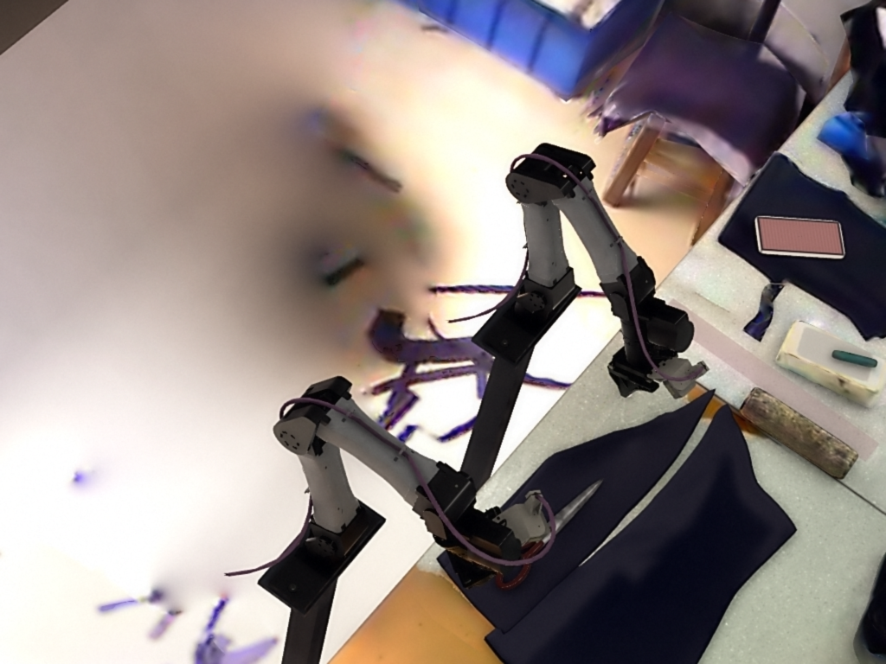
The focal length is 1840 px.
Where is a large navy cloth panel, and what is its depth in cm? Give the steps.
Location: (680, 538)
Edge pixels: (616, 534), (713, 634)
Size in pixels = sqrt((713 - 616)^2 + (634 - 534)^2) = 139 px
Real size ≈ 23.3 cm
Distance from the camera = focal length * real size / size in pixels = 1840 * 23.3 / 139 = 308.4 cm
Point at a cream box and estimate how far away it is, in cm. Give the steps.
Location: (857, 381)
Edge pixels: (784, 339), (883, 387)
Size in pixels = sqrt((883 - 784)^2 + (387 - 339)^2) = 110 px
Real size ≈ 19.6 cm
Distance from the camera = focal length * real size / size in pixels = 1840 * 19.6 / 110 = 327.9 cm
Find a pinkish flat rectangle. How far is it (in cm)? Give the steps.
Location: (773, 233)
Edge pixels: (757, 234), (842, 240)
Size in pixels = sqrt((842 - 757)^2 + (240 - 234)^2) = 85 px
Real size ≈ 17.0 cm
Distance from the camera = focal length * real size / size in pixels = 1840 * 17.0 / 85 = 368.0 cm
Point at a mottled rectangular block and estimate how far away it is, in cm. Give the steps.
Location: (795, 430)
Edge pixels: (745, 398), (851, 467)
Size in pixels = sqrt((851 - 745)^2 + (467 - 398)^2) = 126 px
Real size ≈ 22.1 cm
Distance from the camera = focal length * real size / size in pixels = 1840 * 22.1 / 126 = 322.7 cm
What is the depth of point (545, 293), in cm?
322.0
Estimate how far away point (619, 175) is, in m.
4.467
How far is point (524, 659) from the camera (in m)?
2.986
